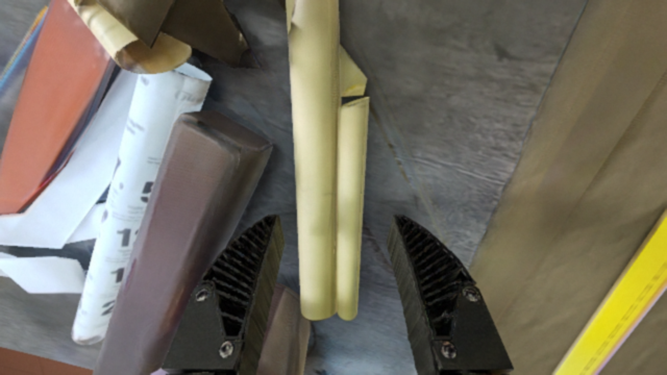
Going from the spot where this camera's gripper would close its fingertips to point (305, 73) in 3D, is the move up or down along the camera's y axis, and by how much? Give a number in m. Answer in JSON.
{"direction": "up", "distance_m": 0.081}

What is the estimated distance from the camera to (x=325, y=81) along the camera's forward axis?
127mm

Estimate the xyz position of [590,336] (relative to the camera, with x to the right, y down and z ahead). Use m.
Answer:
(0.213, 0.124, 0.199)

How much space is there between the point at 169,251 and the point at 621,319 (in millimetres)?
341

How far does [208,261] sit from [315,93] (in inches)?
5.33

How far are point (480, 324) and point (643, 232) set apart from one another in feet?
0.602

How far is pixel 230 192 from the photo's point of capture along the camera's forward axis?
141 millimetres

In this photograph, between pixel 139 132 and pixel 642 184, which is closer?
pixel 139 132

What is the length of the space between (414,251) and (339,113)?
0.085 meters

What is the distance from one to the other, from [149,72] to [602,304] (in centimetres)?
34.1

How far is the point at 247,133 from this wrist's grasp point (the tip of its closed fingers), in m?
0.078

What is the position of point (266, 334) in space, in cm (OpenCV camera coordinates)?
(-4.5, 9.9, 16.2)

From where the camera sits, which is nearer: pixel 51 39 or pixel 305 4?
pixel 305 4

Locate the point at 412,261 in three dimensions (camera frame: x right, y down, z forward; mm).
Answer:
(36, 34, 108)

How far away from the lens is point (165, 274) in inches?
6.17

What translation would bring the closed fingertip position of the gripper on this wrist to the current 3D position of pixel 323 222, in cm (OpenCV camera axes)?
(-0.8, 0.1, 1.3)

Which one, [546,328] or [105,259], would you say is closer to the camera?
[105,259]

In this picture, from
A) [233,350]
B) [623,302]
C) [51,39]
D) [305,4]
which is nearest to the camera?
[233,350]

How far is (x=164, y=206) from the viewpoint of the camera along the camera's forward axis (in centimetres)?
14.0

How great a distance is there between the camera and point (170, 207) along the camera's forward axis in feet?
0.460

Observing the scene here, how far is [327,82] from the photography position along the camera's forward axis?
0.419 ft

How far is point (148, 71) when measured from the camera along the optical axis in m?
0.114

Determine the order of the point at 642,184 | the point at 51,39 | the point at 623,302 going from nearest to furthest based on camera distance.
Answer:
1. the point at 51,39
2. the point at 642,184
3. the point at 623,302

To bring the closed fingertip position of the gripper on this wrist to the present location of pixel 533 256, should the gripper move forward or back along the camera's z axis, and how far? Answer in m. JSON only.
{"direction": "forward", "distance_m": 0.039}

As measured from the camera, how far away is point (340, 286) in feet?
0.583

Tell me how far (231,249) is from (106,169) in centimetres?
13.9

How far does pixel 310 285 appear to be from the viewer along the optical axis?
17.3 centimetres
